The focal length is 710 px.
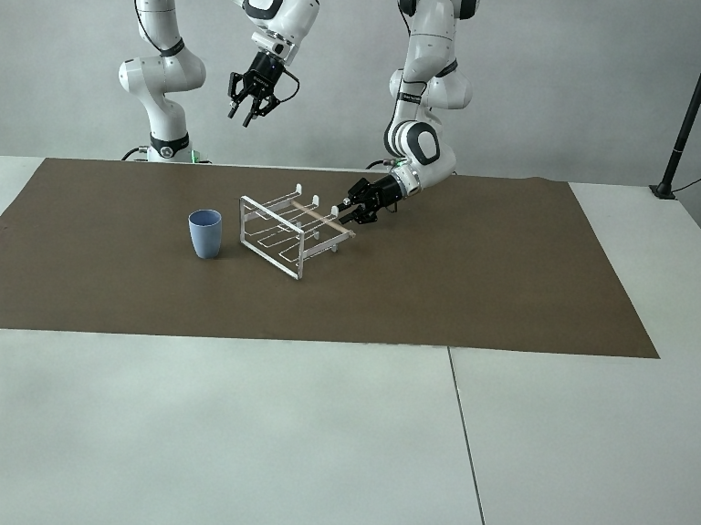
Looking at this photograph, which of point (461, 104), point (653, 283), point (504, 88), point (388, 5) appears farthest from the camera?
point (504, 88)

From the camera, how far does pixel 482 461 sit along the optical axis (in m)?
1.298

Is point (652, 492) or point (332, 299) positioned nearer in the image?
point (652, 492)

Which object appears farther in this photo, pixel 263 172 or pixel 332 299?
pixel 263 172

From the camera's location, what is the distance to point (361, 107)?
270.2cm

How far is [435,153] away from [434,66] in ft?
0.731

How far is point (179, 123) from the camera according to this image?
221.7cm

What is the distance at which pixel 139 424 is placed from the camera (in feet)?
4.348

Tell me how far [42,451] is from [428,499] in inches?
26.94

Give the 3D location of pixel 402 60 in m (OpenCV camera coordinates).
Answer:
(0.188, -0.737, 2.599)

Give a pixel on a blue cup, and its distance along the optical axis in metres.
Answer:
[206, 229], 1.705 metres

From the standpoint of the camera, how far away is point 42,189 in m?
2.004

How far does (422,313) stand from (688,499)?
2.114 ft

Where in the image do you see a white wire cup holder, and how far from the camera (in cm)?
(247, 217), 181.6 cm

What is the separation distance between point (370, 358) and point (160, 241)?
0.666 m

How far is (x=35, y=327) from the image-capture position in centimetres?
152.5

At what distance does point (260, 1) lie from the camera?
66.95 inches

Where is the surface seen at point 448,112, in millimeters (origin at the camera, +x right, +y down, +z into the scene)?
(374, -572, 2716)

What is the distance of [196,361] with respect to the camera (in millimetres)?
1470
